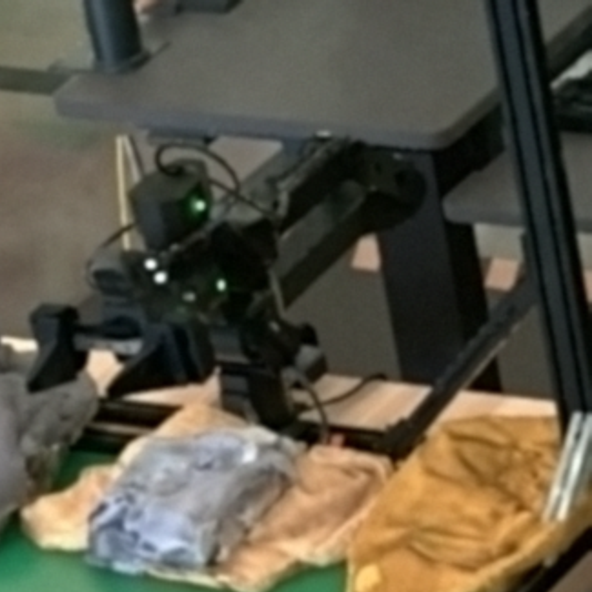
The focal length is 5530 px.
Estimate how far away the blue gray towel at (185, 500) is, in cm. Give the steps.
Actual size ≈ 16.5 cm
Endpoints: (92, 507), (283, 494)
Size in pixels = √((283 − 92)² + (507 − 494)²) = 191 px
Depth = focal length × actual size / size in pixels = 5530 × 16.5 / 191 = 477.7 cm
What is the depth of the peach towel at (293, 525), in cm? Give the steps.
Actual size ≈ 19.6 cm
Endpoints: (209, 584), (388, 459)
Size in pixels = √((388 − 209)² + (584 − 459)²) = 218 px
Depth = focal length × actual size / size in pixels = 5530 × 19.6 / 218 = 497.2 cm
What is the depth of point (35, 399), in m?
4.990
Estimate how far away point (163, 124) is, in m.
5.287
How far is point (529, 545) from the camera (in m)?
4.623
